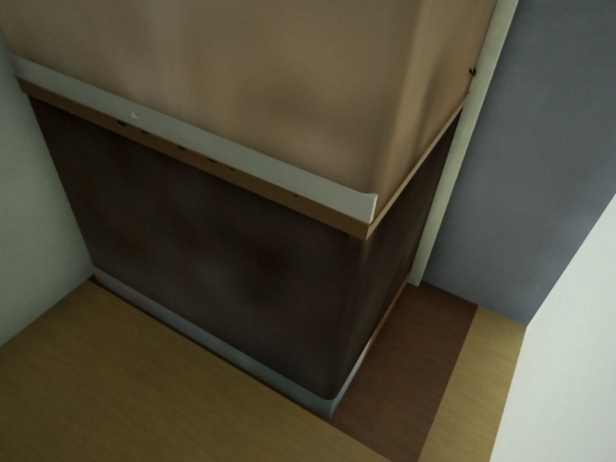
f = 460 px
**Question:** Estimate how far point (268, 447) lies from point (249, 244) in the physical scene.
**Answer:** 1.9 feet.

**Question:** how much further is point (390, 327) than point (249, 244) from the cam
**Answer:** 1.7 feet.

**Question:** how far away is point (437, 212) from the camera in this shot
**Answer:** 4.6 feet.

**Question:** Estimate, in the real 3D scene, the distance from point (43, 67) to point (198, 337).
**Answer:** 2.7 feet.

